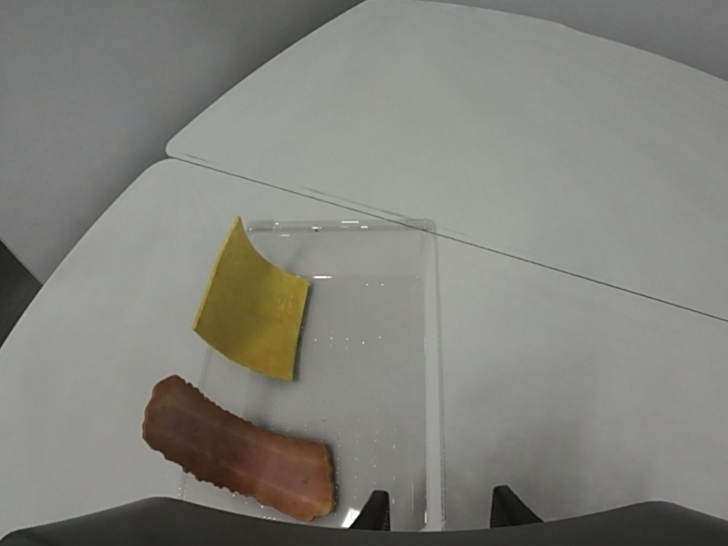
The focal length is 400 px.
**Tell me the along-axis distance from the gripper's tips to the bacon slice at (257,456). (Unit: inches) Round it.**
Roughly 3 inches.

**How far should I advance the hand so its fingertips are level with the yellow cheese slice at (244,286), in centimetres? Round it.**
Around 11 centimetres forward.

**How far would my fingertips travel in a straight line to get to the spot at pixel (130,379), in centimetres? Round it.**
Close to 25 centimetres.

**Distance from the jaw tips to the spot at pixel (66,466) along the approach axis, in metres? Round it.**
Around 0.05 metres forward.

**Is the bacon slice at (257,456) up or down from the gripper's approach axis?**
In the tool frame, pointing straight at the bacon slice at (257,456) requires the gripper to move down.

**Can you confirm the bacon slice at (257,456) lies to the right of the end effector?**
no

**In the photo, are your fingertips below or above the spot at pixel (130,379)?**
The fingertips appear below the spot at pixel (130,379) in the photo.

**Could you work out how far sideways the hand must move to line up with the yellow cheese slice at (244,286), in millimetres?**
122 millimetres to the left to line up with the yellow cheese slice at (244,286).

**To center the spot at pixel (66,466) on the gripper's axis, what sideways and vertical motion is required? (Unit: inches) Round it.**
The sideways and vertical offset from the gripper's axis to the spot at pixel (66,466) is 11 inches to the left and 3 inches down.

